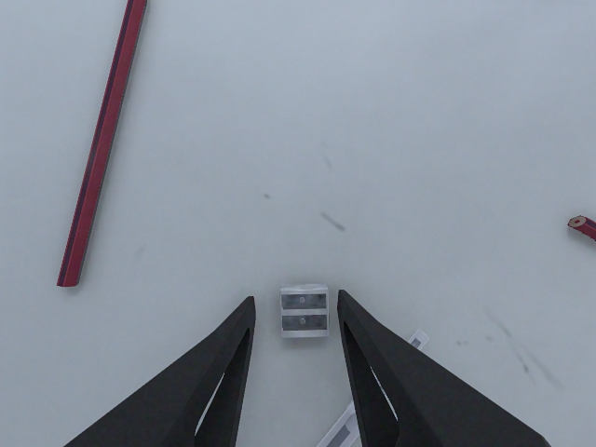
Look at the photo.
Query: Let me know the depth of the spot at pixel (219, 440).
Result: 7.4 centimetres
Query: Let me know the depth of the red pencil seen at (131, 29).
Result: 12.2 centimetres
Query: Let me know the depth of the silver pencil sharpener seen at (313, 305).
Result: 10.6 centimetres
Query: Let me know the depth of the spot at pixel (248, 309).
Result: 9.5 centimetres
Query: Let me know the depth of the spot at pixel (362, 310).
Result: 8.3 centimetres
